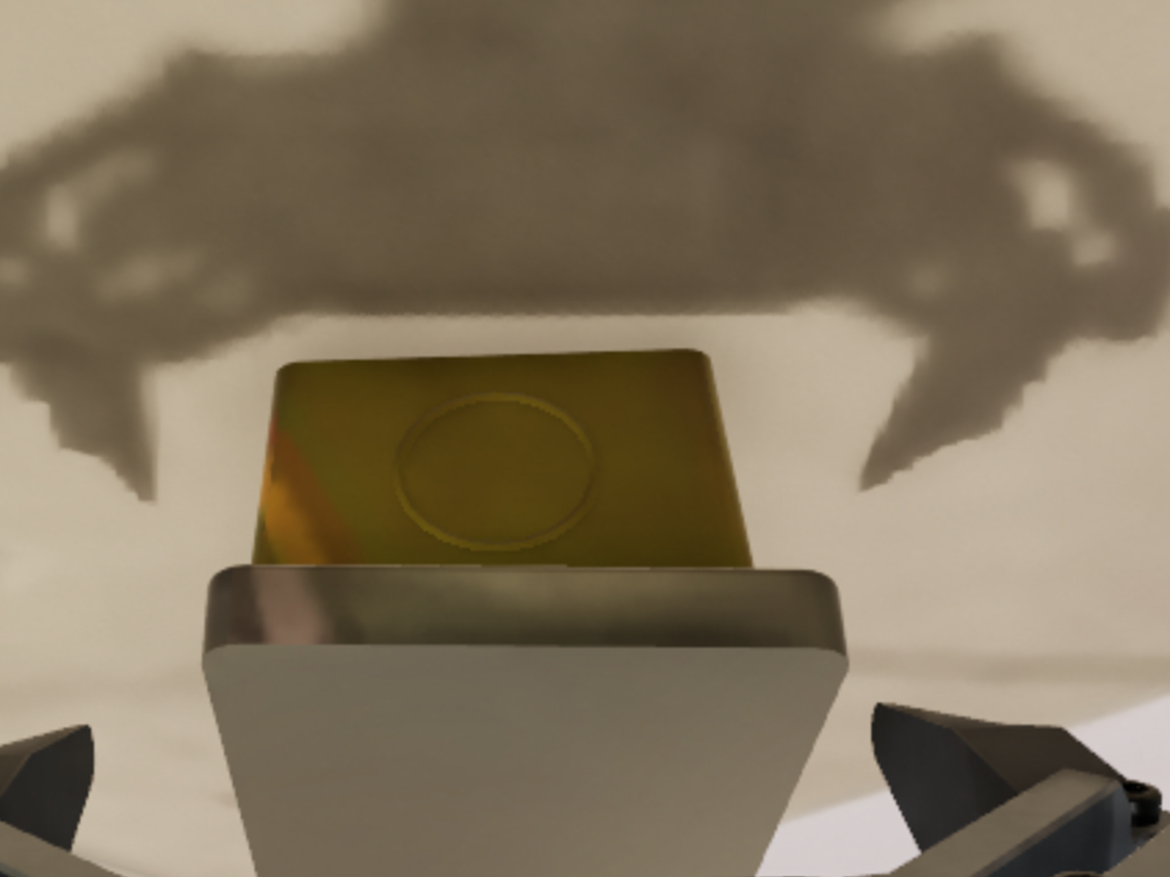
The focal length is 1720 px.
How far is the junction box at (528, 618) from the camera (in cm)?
19.2
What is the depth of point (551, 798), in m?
0.225
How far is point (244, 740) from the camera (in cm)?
20.9
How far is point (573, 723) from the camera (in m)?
0.206
